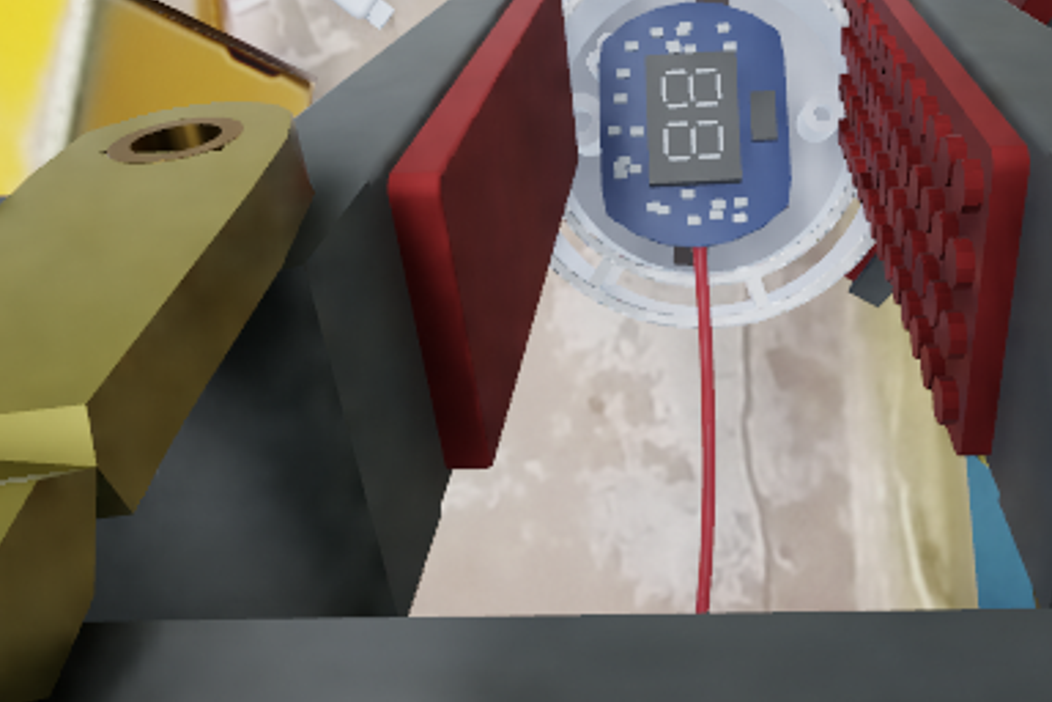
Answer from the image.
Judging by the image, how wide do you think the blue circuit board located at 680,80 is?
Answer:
23 mm
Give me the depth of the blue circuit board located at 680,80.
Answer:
117 mm
